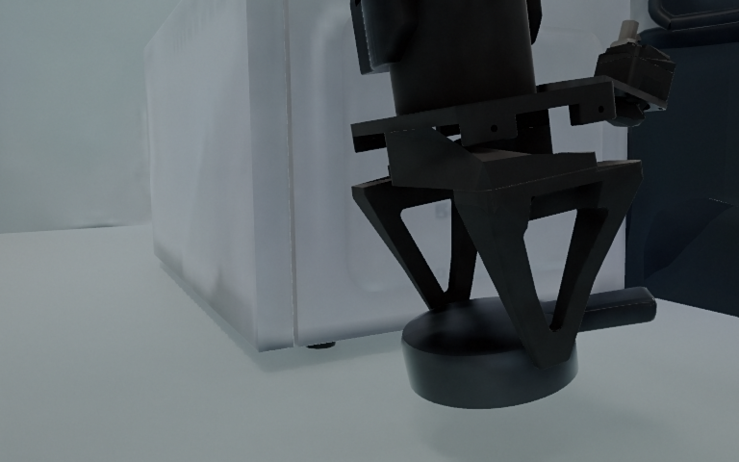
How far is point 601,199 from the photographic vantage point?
0.220m

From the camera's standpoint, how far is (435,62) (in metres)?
0.233

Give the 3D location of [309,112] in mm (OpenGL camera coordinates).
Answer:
(-35, 70, -376)

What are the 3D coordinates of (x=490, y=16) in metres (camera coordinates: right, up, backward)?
(0.043, 0.077, -0.229)

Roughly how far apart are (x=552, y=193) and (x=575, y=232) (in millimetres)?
28

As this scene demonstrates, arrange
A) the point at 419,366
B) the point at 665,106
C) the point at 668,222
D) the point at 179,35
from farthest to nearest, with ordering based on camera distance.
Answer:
the point at 668,222 → the point at 179,35 → the point at 665,106 → the point at 419,366

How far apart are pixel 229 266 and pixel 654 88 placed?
0.273 m

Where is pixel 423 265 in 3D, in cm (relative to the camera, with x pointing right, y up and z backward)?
(2.6, -1.6, -30.1)

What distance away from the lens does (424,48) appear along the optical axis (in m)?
0.234

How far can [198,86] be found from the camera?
478mm

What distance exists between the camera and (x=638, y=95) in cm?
28.0

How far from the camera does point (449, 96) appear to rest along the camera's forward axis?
0.766ft

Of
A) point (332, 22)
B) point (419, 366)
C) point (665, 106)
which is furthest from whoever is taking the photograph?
point (332, 22)

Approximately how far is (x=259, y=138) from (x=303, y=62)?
0.052m

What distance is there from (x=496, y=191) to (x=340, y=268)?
0.204m

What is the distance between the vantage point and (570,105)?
224mm

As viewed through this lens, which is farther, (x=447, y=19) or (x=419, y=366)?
(x=419, y=366)

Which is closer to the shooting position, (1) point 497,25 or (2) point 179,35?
(1) point 497,25

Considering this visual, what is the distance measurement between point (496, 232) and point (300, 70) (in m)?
0.207

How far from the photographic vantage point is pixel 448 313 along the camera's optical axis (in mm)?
284

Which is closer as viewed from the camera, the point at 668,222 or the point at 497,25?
the point at 497,25

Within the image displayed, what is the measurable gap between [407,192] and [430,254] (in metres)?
0.127

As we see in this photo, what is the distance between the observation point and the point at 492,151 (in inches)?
8.19
